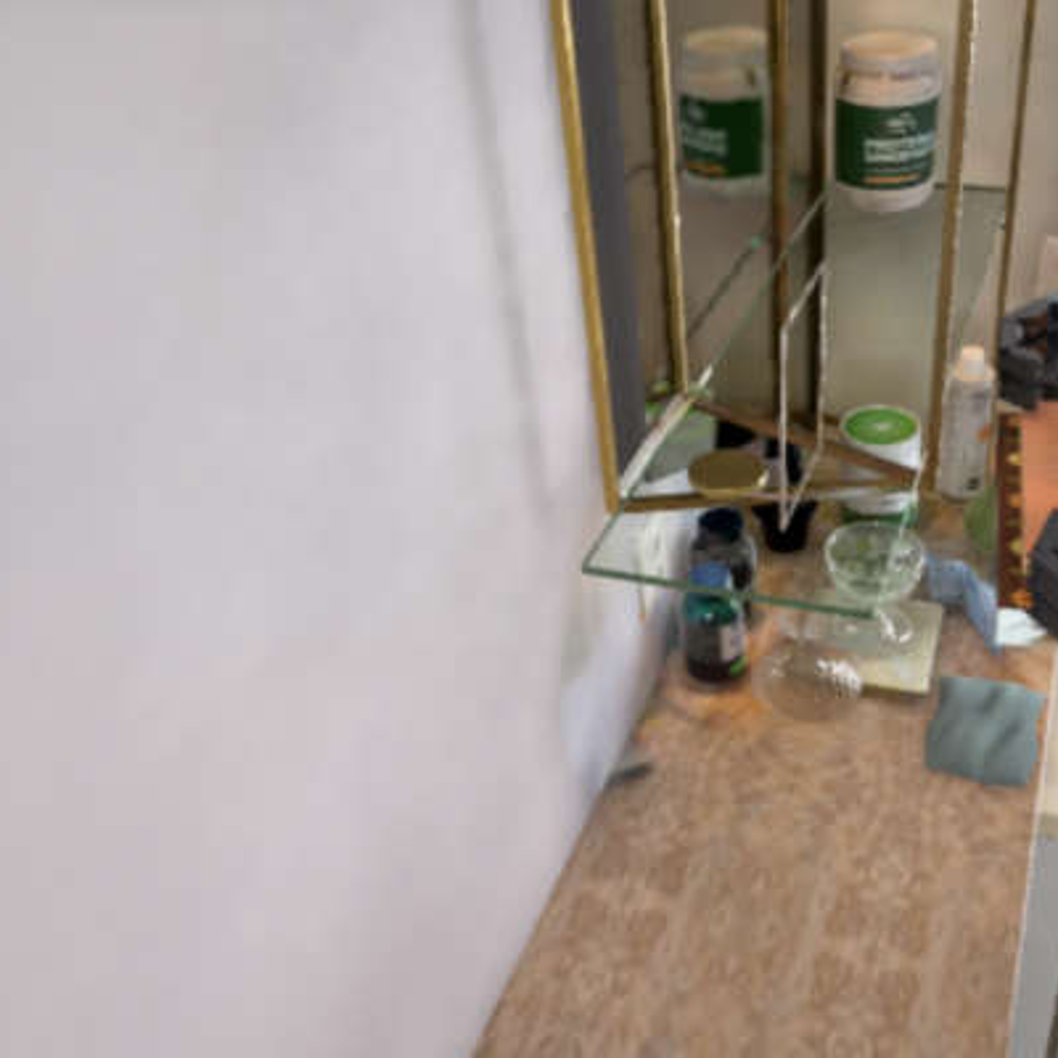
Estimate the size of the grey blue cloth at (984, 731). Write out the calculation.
Actual size ≈ 10.8 cm
Edges: (931, 724), (1036, 738)
Apparent size = √((1036 − 931)² + (738 − 724)²) = 106 px
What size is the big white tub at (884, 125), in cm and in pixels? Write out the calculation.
Actual size ≈ 16.2 cm
Edges: (886, 72), (886, 210)
Apparent size = 210 − 72 = 138 px
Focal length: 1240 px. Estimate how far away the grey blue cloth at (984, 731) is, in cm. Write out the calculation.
Depth = focal length × actual size / apparent size = 1240 × 10.8 / 106 = 126.3 cm
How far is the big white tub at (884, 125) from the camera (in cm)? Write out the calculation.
Depth = focal length × actual size / apparent size = 1240 × 16.2 / 138 = 145.6 cm
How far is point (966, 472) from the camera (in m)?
1.628
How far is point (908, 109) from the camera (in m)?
1.457
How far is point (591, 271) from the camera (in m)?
0.941
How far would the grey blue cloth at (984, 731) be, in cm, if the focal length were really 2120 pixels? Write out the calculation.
Depth = focal length × actual size / apparent size = 2120 × 10.8 / 106 = 216.0 cm
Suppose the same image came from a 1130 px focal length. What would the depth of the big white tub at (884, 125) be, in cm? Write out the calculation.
Depth = focal length × actual size / apparent size = 1130 × 16.2 / 138 = 132.7 cm
